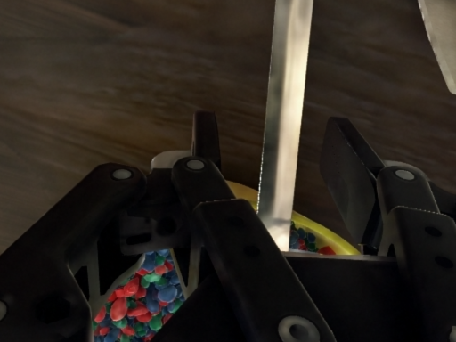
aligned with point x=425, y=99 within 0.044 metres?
no
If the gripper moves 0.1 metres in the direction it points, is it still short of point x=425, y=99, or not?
no
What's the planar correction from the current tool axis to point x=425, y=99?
right: 0.083 metres, down: 0.011 metres
